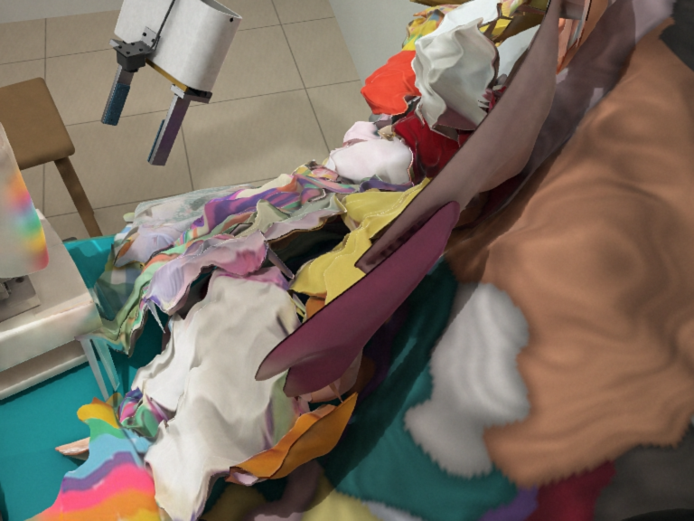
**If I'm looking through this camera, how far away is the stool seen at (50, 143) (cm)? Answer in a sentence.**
The camera is 185.5 cm from the stool seen at (50, 143).

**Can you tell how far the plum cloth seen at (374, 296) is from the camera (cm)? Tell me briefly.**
Depth: 54.6 cm.

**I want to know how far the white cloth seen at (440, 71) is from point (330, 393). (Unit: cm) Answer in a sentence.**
I get 36.5 cm.

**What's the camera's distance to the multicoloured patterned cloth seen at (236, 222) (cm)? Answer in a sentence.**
Its depth is about 90.0 cm.

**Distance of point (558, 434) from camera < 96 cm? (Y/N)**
Y.

